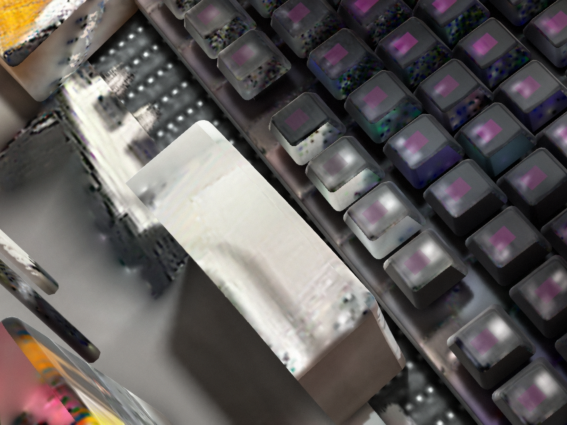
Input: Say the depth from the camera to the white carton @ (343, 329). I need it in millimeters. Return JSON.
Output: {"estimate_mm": 295}
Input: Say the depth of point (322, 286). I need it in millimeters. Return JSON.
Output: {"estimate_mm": 299}
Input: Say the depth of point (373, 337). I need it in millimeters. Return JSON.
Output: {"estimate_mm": 312}
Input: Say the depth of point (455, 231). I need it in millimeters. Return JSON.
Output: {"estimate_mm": 340}
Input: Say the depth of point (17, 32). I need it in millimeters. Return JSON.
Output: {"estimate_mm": 391}
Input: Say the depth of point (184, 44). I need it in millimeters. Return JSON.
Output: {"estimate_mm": 392}
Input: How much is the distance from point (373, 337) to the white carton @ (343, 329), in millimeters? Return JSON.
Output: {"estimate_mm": 19}
